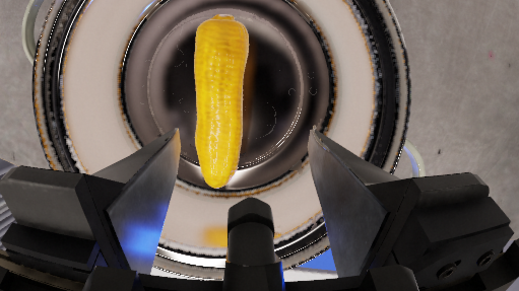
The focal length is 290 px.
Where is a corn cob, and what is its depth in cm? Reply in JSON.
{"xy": [217, 75], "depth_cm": 19.4}
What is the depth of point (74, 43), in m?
0.171
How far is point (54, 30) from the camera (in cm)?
16.1
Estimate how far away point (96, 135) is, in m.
0.207
